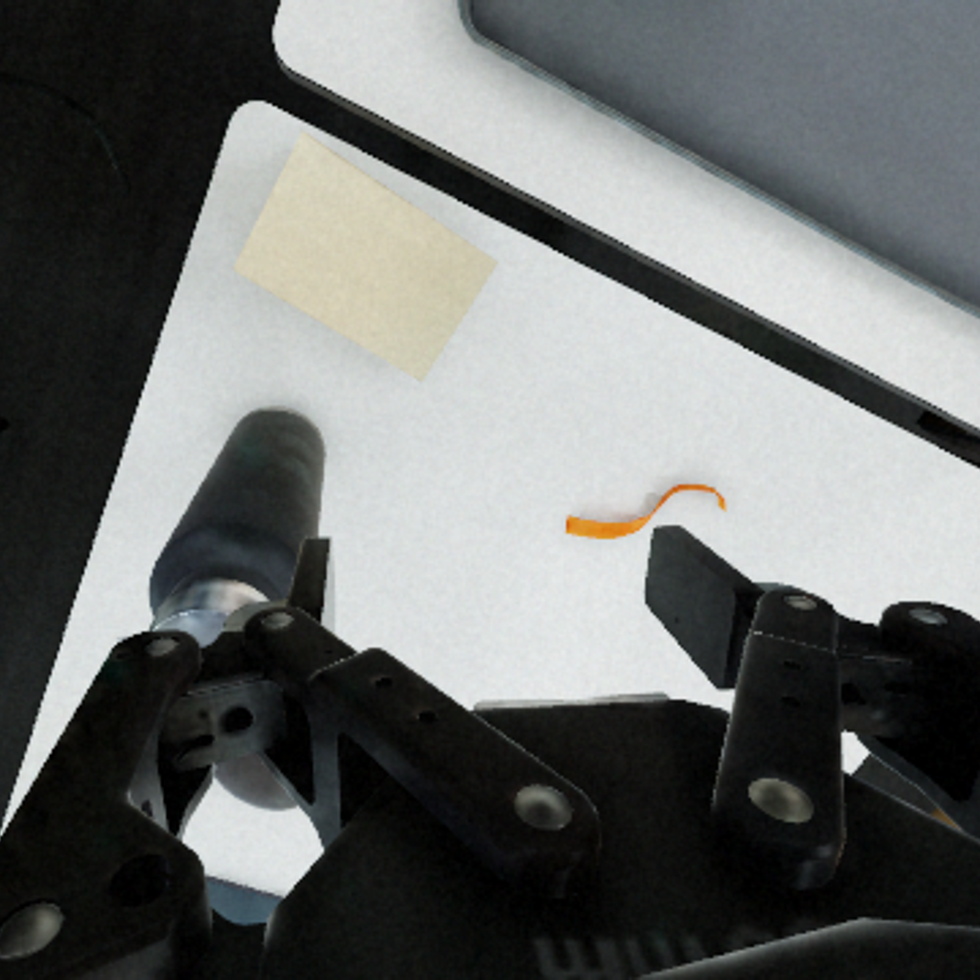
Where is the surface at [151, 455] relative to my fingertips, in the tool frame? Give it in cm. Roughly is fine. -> The gripper should go 19 centimetres left, 7 centimetres down and 32 centimetres forward.
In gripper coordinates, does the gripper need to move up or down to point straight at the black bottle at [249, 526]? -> It's down in the gripper's frame.
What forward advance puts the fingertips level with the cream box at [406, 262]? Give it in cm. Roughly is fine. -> About 26 centimetres.
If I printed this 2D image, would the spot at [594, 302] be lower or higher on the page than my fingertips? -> In the 2D image, the spot at [594, 302] appears higher than the fingertips.
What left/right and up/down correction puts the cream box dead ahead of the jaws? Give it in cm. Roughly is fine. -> 0 centimetres left and 7 centimetres up.
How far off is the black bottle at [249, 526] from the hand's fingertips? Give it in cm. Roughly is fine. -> It's 14 centimetres.
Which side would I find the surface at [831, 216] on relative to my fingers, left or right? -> It's right for the surface at [831, 216].
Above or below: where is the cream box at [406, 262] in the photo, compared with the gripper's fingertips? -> The cream box at [406, 262] appears above the gripper's fingertips in the photo.
